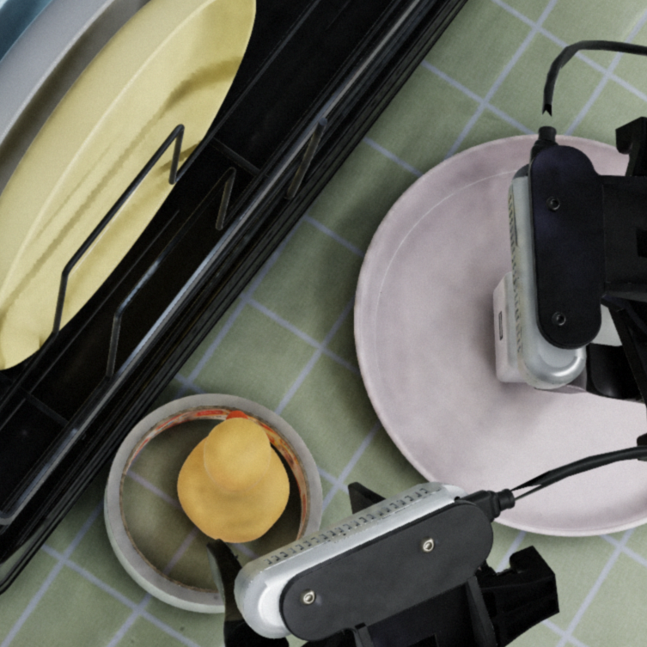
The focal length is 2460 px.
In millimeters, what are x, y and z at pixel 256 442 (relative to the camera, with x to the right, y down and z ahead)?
(-28, 49, 1023)

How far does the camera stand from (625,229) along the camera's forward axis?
95.5 cm

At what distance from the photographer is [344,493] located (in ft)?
3.492

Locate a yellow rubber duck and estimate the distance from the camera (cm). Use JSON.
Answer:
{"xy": [234, 478], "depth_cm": 102.2}

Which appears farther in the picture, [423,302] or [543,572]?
[423,302]

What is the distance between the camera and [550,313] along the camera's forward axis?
934 millimetres

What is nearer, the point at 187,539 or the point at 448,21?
the point at 187,539

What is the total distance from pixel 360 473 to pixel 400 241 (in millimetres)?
107

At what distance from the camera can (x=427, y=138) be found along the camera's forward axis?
1119mm

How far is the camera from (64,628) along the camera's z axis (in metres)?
1.029

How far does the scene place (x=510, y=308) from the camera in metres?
1.066

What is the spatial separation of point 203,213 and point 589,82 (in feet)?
0.645

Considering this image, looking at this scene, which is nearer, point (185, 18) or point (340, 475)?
point (185, 18)

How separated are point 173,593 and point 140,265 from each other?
14.6cm

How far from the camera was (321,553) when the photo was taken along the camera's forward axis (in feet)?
2.753

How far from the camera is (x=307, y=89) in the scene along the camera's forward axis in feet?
3.623

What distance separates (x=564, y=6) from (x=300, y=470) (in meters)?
0.263

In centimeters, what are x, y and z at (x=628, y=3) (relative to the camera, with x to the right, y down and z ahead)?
(14.3, -15.0, 115.4)
